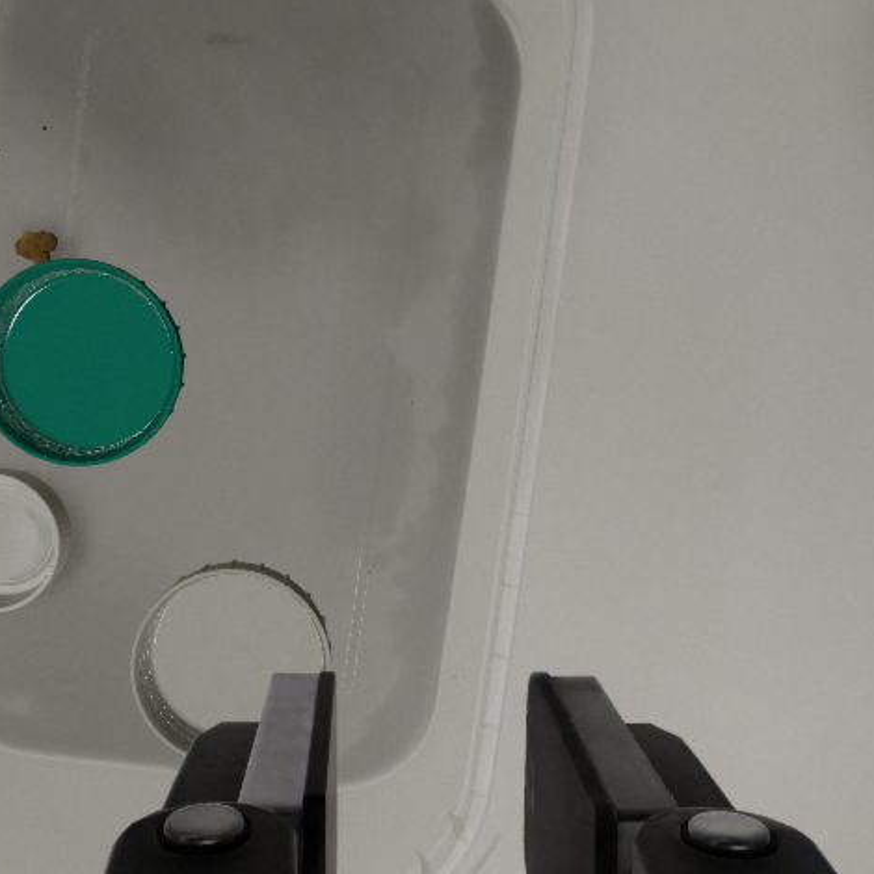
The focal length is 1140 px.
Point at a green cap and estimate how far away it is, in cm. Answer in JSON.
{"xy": [67, 331], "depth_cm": 23.0}
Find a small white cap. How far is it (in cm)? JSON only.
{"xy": [23, 536], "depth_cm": 23.4}
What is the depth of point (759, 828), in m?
0.07
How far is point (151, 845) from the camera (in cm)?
7.2
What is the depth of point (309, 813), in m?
0.08
